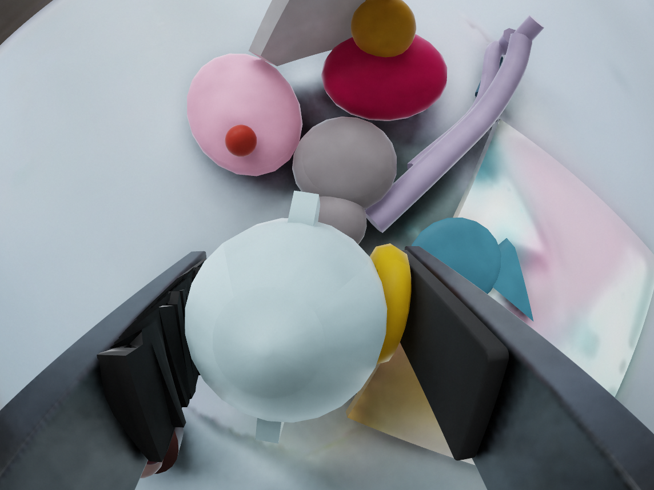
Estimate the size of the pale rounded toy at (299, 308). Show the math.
Physical span ~ 3.0 cm
Opposite edges: (210, 388), (364, 251)
Apparent span = sqrt((364 - 210)**2 + (388 - 251)**2) = 206 px
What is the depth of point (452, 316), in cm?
4.5
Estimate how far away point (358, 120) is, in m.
0.102
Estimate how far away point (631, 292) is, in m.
0.115
